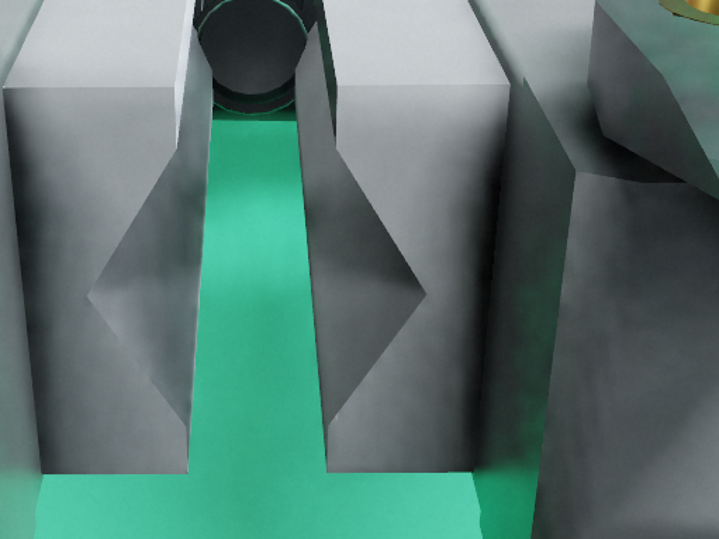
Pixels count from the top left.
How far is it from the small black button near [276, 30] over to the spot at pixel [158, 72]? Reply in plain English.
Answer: Best guess: 5.5 cm.
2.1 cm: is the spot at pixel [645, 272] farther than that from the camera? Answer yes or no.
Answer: Yes
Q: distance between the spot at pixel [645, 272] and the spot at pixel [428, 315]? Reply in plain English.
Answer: They're about 1.7 cm apart.
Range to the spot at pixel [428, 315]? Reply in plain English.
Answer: Roughly 6.1 cm from the viewpoint.
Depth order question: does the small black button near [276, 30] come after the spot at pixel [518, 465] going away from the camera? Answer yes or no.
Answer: Yes
